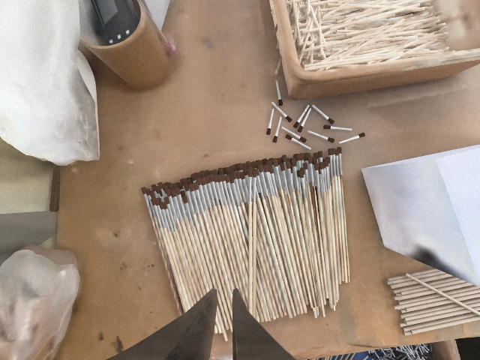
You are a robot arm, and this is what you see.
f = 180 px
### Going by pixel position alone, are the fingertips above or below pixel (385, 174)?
below

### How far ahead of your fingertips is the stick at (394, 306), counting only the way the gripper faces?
approximately 0.077 meters

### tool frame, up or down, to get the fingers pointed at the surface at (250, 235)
down

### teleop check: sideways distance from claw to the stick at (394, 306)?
right: 0.207 meters

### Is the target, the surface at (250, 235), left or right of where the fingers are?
right

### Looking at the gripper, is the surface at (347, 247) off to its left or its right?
right

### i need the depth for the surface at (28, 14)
approximately 0.187 meters

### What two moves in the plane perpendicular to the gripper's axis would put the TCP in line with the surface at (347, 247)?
right: 0.153 meters, down: 0.077 meters

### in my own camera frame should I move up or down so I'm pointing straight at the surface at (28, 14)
up

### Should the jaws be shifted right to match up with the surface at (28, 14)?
no

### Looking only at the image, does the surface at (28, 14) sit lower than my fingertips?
no

